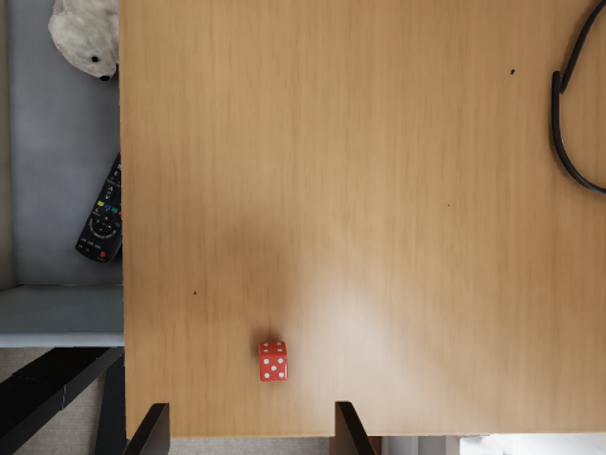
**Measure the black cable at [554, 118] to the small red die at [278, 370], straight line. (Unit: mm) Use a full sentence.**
The straight-line distance between the black cable at [554, 118] and the small red die at [278, 370] is 215 millimetres.

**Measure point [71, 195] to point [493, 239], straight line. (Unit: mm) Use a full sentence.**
The straight-line distance between point [71, 195] and point [493, 239] is 484 millimetres.

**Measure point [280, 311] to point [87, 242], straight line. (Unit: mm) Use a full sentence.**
The straight-line distance between point [280, 311] and point [87, 242] is 330 millimetres.

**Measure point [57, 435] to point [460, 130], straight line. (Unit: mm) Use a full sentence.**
The straight-line distance between point [57, 435] and point [460, 130] is 1325 millimetres.

